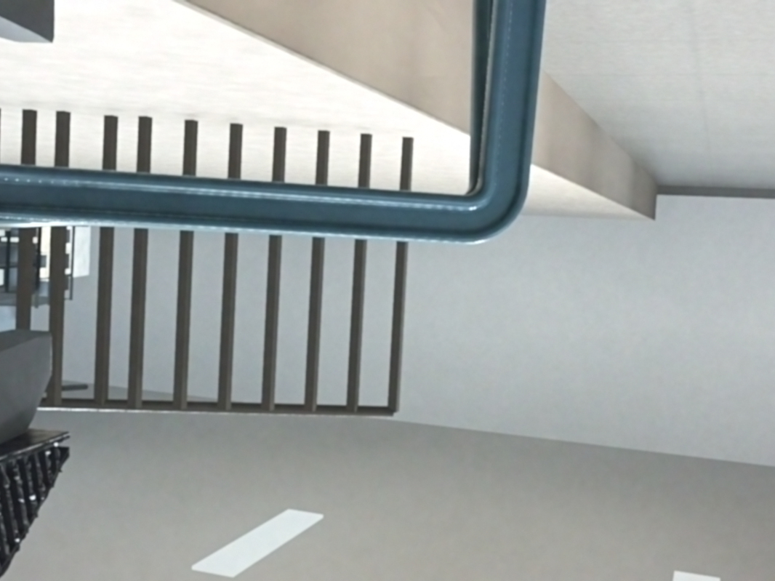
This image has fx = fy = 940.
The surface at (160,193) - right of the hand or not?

yes

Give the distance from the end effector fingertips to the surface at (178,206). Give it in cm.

2.9 centimeters

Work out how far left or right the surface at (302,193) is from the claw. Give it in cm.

4.6 centimeters right

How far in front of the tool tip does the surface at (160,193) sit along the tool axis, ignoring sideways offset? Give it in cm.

2.0 centimeters

